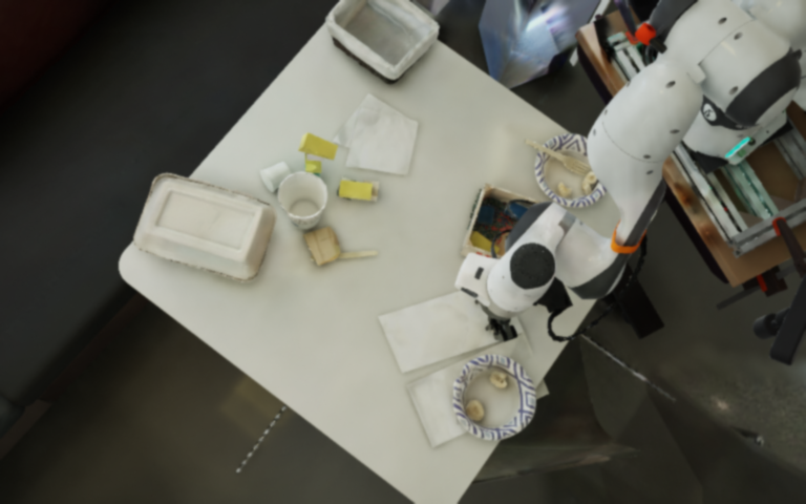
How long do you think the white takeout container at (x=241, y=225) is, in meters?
0.24 m.
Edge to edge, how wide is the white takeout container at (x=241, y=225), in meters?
0.15 m.
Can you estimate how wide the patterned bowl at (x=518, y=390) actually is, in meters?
0.15 m.
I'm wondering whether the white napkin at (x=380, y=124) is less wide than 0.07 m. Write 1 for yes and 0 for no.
0
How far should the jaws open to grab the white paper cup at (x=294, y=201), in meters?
0.09 m.
